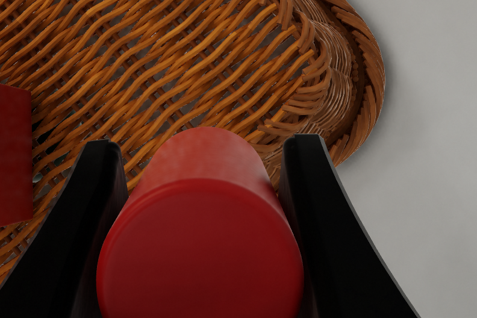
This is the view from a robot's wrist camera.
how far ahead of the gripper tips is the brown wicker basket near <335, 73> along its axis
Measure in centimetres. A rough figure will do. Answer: approximately 11cm
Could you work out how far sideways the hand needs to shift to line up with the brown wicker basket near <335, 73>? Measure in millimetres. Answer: right by 47mm
